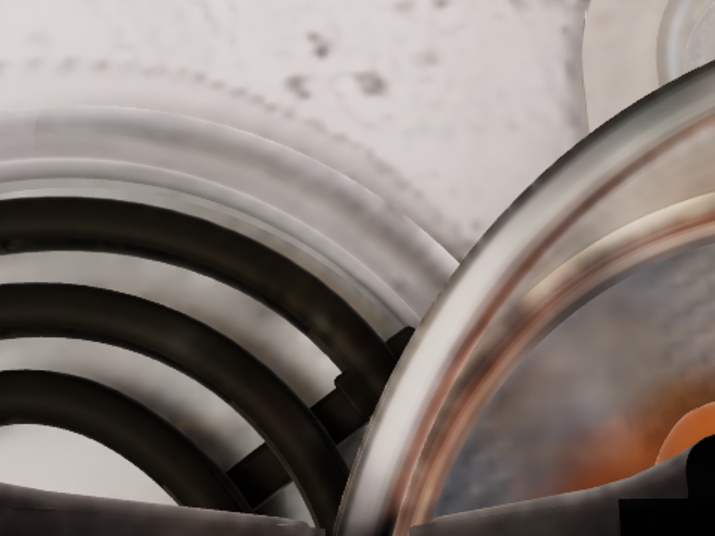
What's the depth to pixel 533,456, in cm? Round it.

~10 centimeters

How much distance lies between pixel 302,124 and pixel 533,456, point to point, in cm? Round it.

~7 centimeters

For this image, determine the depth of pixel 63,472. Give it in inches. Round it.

~5 inches

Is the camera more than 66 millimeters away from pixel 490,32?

Yes

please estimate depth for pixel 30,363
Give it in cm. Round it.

~14 centimeters

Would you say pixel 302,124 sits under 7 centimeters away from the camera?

No

